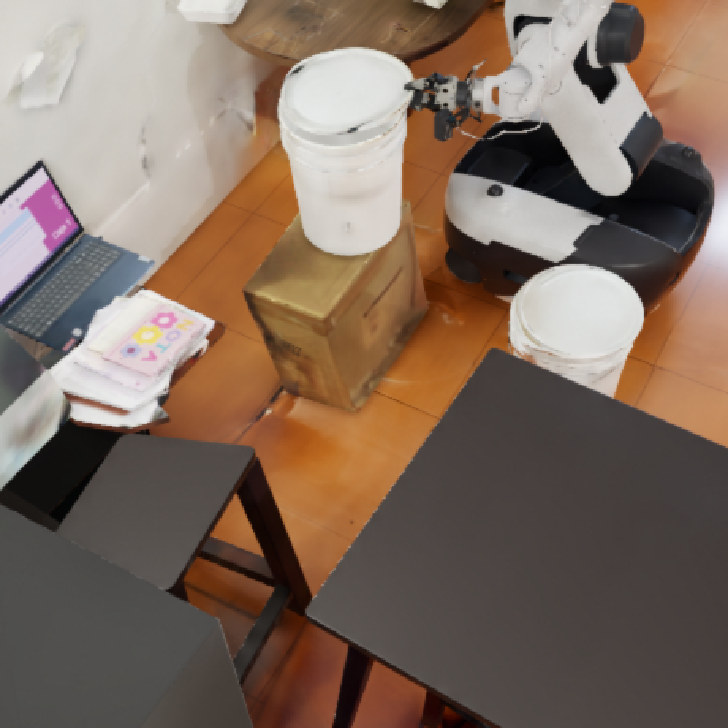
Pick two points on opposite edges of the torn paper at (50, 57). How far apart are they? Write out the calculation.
True span ≈ 20.9 cm
Endpoints: (31, 105), (64, 26)
Apparent span = √((64 − 31)² + (105 − 26)²) = 86 px
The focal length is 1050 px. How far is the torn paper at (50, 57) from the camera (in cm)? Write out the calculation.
Distance from the camera = focal length × true span / apparent span = 1050 × 20.9 / 86 = 255.2 cm
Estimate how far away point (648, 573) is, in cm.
175.7
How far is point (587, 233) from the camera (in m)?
2.83
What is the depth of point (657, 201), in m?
3.07
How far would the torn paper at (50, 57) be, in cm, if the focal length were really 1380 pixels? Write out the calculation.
Distance from the camera = focal length × true span / apparent span = 1380 × 20.9 / 86 = 335.4 cm
